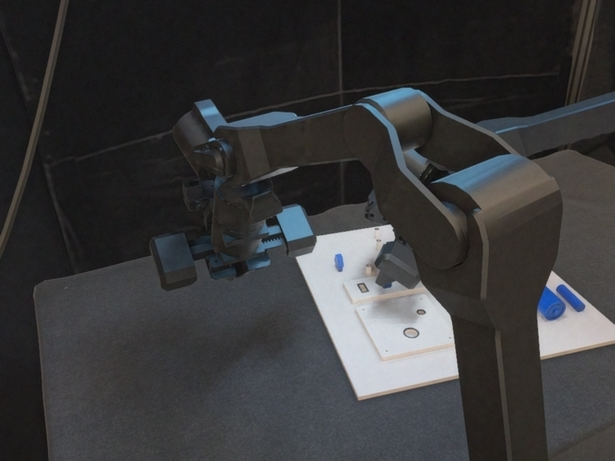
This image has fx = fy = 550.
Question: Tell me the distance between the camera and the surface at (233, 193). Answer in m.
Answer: Approximately 0.527 m

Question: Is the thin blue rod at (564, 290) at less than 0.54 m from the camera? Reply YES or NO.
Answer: NO

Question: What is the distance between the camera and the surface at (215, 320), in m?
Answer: Approximately 0.812 m

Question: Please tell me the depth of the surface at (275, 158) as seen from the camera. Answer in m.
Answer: Approximately 0.445 m

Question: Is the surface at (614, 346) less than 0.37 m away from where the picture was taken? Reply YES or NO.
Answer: NO

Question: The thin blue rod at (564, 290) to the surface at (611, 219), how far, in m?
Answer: Approximately 0.309 m

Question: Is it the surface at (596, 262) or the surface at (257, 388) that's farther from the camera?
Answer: The surface at (596, 262)

